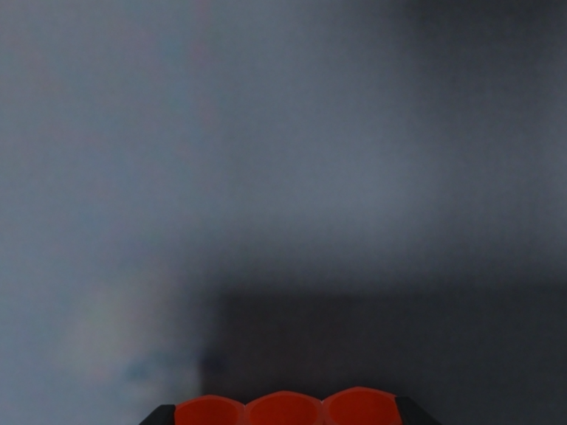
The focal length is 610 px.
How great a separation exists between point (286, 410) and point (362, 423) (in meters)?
0.014

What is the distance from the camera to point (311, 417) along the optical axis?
0.110 meters

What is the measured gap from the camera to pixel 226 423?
11.3 centimetres

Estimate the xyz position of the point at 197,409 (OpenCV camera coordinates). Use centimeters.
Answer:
(-1.6, 3.6, 11.3)

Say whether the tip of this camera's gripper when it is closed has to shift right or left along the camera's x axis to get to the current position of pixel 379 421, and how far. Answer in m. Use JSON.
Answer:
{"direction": "right", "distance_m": 0.017}

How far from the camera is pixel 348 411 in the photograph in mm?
113

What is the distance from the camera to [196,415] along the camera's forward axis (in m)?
0.113

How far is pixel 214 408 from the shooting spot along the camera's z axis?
0.370 ft

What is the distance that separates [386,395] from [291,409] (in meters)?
0.018

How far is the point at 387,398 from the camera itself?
0.110m

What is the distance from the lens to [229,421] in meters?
0.112

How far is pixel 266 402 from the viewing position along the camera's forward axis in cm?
11.2

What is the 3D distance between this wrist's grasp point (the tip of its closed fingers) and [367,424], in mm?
15

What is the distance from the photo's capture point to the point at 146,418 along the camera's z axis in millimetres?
102

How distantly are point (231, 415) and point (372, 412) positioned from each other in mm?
26

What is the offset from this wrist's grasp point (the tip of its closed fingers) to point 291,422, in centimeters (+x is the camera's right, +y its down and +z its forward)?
(0.1, -0.1, 0.0)

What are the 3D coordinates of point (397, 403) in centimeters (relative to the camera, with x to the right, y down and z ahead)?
(2.0, 3.3, 10.6)

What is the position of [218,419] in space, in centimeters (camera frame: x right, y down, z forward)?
(-1.2, 3.9, 11.3)

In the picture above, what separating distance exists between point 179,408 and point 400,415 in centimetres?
3.9
